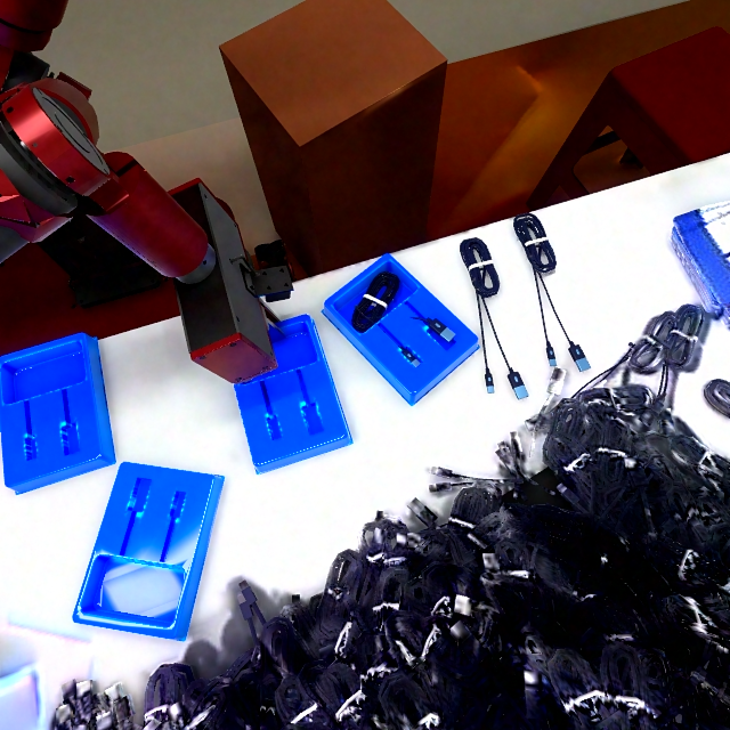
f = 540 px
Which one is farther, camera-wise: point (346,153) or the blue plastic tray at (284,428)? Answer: point (346,153)
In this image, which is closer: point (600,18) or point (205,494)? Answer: point (205,494)
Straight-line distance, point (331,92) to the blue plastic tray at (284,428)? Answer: ~70.5 cm
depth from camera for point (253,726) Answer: ~38.8 cm
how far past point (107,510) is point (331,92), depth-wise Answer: ~46.5 cm
